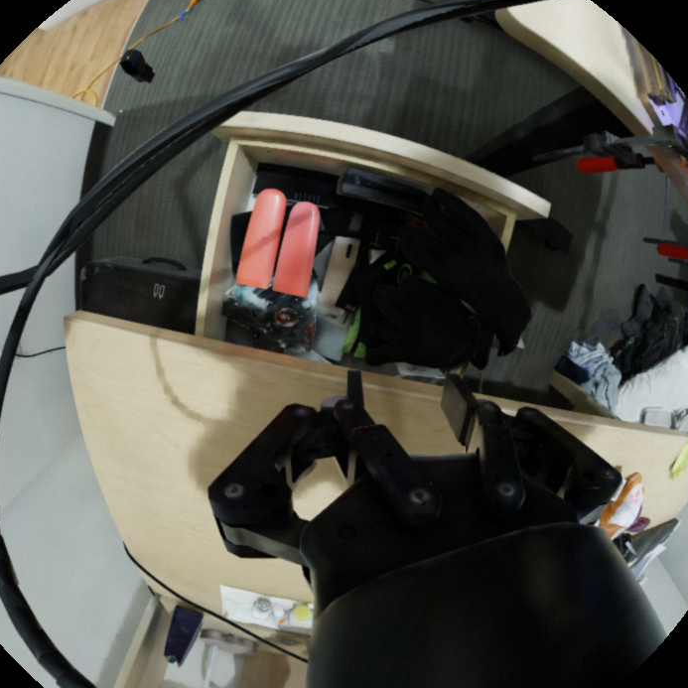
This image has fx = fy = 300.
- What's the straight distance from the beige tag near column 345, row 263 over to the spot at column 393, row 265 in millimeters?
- 58 mm.
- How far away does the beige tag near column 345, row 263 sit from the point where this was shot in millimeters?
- 362 mm.
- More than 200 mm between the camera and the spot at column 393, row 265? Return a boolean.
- True
